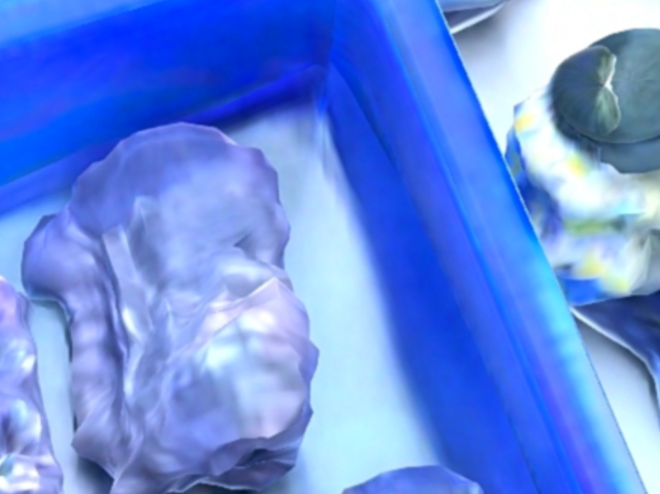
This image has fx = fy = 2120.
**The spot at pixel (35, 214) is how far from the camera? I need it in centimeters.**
42.8

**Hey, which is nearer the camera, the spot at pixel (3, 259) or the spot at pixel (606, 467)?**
spot at pixel (606, 467)

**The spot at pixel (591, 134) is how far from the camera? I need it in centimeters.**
38.2

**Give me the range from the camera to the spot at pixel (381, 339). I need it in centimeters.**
42.4

